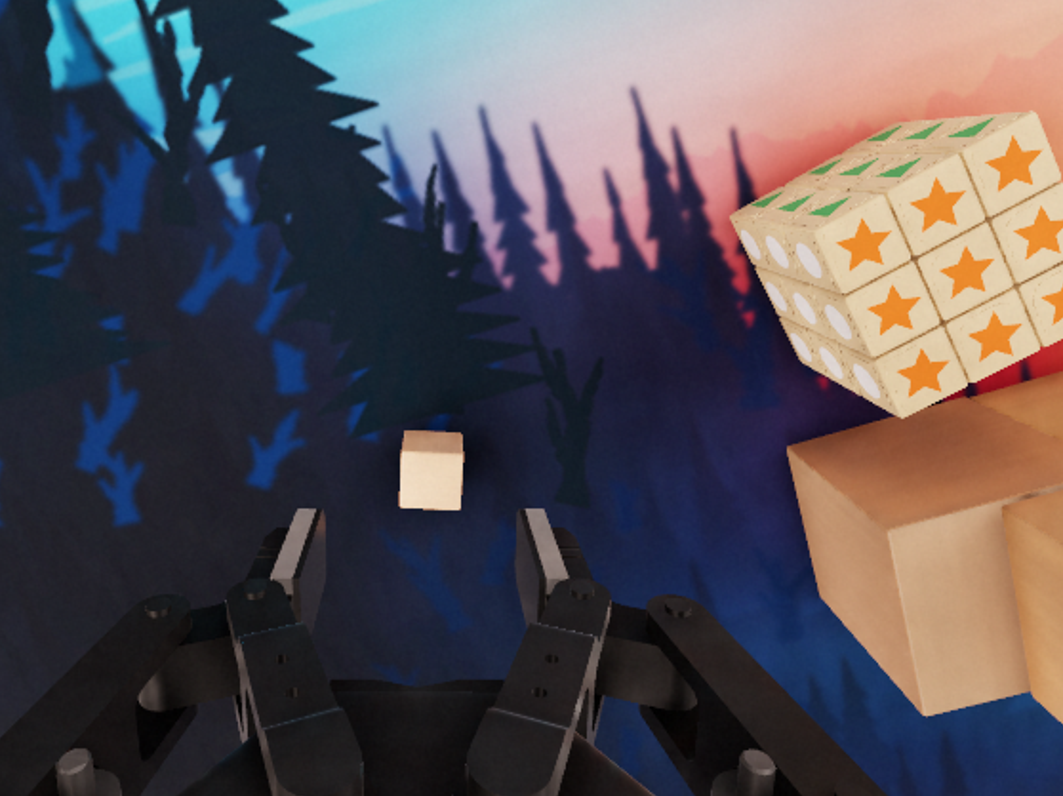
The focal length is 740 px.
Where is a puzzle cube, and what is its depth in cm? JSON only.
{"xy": [951, 258], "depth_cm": 18.0}
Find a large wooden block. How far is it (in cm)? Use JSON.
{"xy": [955, 644], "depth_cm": 20.1}
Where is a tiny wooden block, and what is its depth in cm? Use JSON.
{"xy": [441, 488], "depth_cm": 23.7}
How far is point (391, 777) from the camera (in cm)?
11.1
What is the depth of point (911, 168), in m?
0.182
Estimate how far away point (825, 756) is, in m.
0.113
